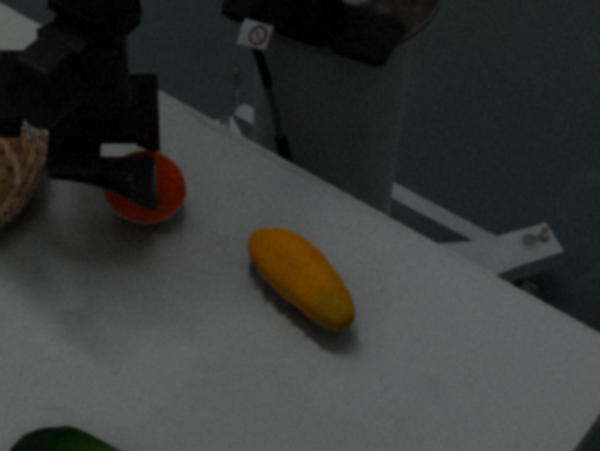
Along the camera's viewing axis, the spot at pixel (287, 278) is 168cm out.
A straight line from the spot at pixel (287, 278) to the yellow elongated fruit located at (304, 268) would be 2cm long.
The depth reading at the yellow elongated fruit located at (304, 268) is 168cm.
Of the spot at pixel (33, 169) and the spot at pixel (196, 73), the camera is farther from the spot at pixel (196, 73).
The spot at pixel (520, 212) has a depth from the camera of 282cm.
